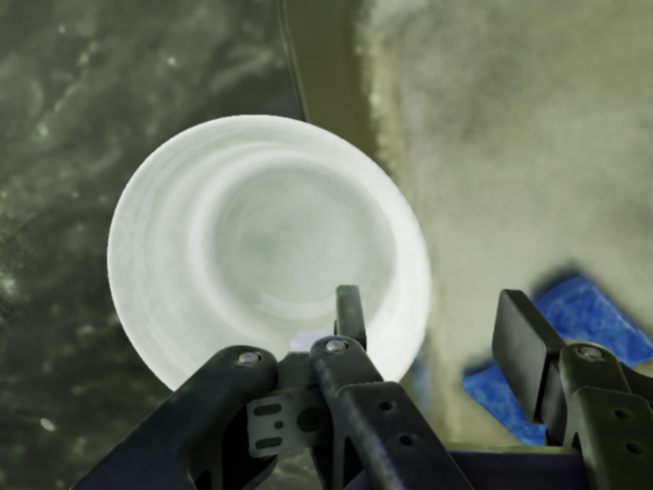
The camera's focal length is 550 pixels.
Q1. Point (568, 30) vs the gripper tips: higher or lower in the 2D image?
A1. Higher.

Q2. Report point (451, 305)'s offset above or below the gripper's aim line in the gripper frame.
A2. Down: 87 millimetres.

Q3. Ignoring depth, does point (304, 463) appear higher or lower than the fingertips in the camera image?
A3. Lower.

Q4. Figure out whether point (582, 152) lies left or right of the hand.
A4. Right.

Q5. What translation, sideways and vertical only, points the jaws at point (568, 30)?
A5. Right: 110 millimetres; up: 93 millimetres.

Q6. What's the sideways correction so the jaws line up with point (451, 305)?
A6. Right: 55 millimetres.

